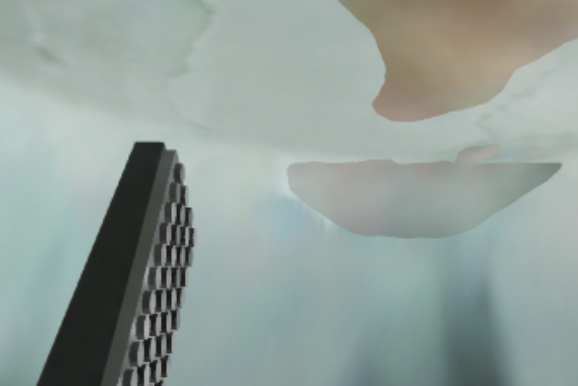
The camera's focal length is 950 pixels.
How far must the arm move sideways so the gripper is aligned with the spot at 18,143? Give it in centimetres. Left: 7.2 cm
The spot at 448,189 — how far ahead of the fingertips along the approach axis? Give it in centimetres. 2.3 cm
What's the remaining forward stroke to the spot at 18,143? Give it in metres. 0.012 m
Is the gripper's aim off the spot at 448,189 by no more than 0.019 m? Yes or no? No
